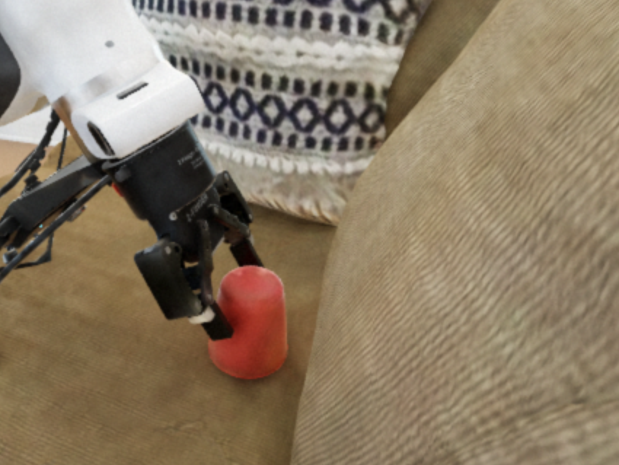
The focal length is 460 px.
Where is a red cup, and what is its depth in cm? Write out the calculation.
Pixel: (251, 314)
Edge pixels: (247, 266), (247, 378)
Size in pixels = 378 - 266 = 112 px
Actual size ~ 10.4 cm
Depth = focal length * actual size / size in pixels = 460 * 10.4 / 112 = 42.7 cm
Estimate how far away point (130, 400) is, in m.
0.403
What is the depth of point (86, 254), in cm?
55.9
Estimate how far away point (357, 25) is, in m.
0.522
